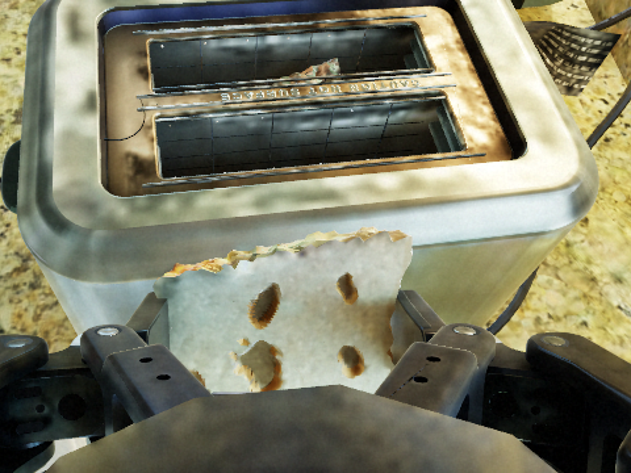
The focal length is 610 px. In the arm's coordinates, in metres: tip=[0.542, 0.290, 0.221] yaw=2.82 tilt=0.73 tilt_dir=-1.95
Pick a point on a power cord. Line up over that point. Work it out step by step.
Power cord: at (597, 134)
Where the gripper would land: (254, 466)
Offset right in the picture ≈ 0.229 m
Offset up in the picture ≈ 0.204 m
Picture right, in the arm's axes = (cos(yaw), sin(yaw)) = (cos(2.82), sin(2.82)) = (-0.949, 0.316)
Picture up, in the arm's axes = (-sin(yaw), cos(yaw)) = (-0.316, -0.949)
Move = offset right · picture right + offset up · picture up = 0.229 · (-0.949, 0.316) + 0.204 · (-0.316, -0.949) = (-0.282, -0.121) m
New position = tip + move = (0.542, 0.290) + (-0.282, -0.121) = (0.260, 0.169) m
Length of the move = √((-0.282)² + (-0.121)²) = 0.307 m
Lined up before moving (within 0.02 m)? 0.307 ≥ 0.02, so no
